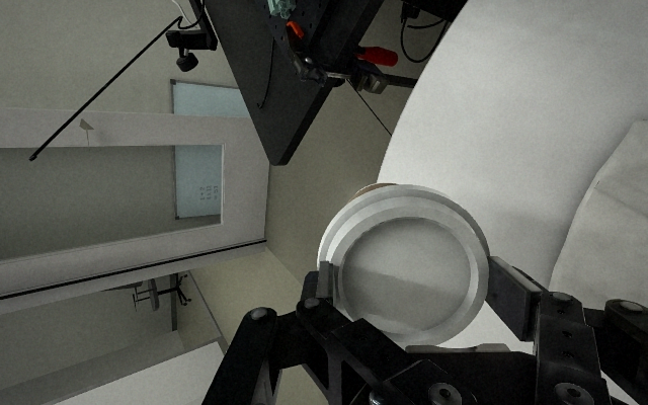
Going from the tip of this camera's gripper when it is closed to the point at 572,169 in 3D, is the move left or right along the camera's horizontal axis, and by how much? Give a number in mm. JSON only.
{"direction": "right", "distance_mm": 152}

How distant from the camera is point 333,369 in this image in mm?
94

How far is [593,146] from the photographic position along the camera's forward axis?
0.233 metres

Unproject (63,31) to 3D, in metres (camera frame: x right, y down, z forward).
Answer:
(-1.207, -0.790, 1.449)

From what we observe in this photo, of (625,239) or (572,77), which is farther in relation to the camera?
(572,77)

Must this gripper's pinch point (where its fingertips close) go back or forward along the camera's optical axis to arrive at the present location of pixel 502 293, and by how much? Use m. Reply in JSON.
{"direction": "back", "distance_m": 0.031}

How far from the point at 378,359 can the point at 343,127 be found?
1.541 m

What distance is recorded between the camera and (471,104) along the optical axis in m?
0.301

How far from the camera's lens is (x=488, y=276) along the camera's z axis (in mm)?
148

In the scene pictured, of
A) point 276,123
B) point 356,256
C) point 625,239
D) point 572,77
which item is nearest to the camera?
point 356,256

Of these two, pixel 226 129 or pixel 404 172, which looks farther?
pixel 226 129

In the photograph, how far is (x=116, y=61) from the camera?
1.607m

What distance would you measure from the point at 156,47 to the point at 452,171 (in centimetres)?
188.4

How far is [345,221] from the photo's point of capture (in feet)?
0.510

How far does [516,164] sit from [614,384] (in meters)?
0.184

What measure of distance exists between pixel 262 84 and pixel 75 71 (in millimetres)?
1560

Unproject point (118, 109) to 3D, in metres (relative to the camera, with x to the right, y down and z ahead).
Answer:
(-1.111, -0.502, 1.696)

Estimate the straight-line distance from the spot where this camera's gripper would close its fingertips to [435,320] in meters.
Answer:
0.030

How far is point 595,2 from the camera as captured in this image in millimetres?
222

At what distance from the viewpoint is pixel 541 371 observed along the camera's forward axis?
7.1 cm

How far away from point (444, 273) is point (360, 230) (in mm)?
48

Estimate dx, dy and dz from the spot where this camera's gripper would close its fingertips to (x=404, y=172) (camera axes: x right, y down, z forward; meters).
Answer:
(0.054, -0.071, 0.206)

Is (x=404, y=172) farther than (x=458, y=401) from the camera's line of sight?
Yes

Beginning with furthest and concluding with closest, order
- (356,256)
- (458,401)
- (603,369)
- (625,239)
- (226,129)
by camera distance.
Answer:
(226,129) > (625,239) > (356,256) > (603,369) > (458,401)

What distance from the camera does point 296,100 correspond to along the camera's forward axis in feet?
1.479

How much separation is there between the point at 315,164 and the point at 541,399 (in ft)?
5.730

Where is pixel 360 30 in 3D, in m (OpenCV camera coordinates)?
(0.042, -0.193, 0.352)
